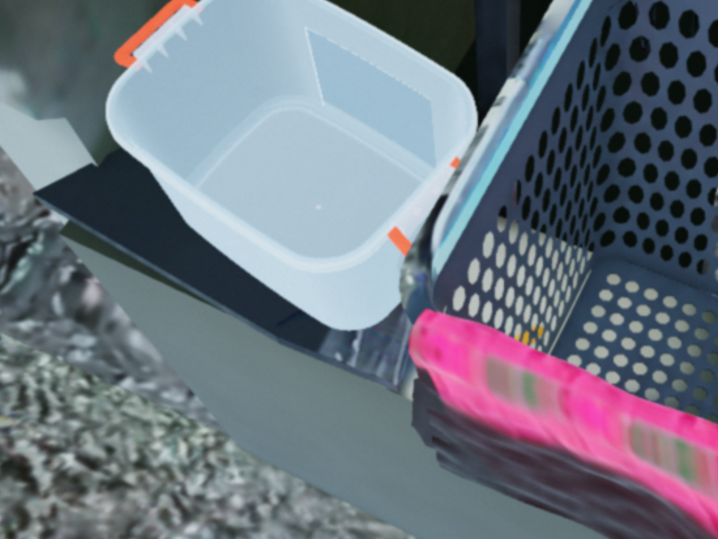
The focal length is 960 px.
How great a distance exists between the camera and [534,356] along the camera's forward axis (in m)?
0.488

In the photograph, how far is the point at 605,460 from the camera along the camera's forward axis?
518 mm

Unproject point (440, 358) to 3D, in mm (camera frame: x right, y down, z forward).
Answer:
(43, 47, 503)

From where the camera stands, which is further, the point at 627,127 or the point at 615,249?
the point at 615,249

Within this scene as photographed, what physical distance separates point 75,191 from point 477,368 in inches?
26.51

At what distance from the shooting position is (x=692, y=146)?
768 millimetres

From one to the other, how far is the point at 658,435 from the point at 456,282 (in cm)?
16.8

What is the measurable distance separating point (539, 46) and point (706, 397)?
16.79 inches

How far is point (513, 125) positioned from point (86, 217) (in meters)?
0.594

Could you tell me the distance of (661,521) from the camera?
0.573 meters

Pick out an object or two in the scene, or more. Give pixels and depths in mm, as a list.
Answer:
- clear plastic storage container [269,103]: 1057 mm
- bright pink cloth [546,452]: 566 mm

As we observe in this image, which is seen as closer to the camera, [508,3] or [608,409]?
[608,409]

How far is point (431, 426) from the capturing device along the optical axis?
0.640 meters

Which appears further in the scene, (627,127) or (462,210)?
(627,127)

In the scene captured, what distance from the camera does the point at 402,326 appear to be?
36.05 inches

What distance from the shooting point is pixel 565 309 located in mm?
904

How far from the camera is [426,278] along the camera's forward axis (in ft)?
1.726

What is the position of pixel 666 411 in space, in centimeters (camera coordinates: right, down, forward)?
(15.1, 7.0, 46.6)
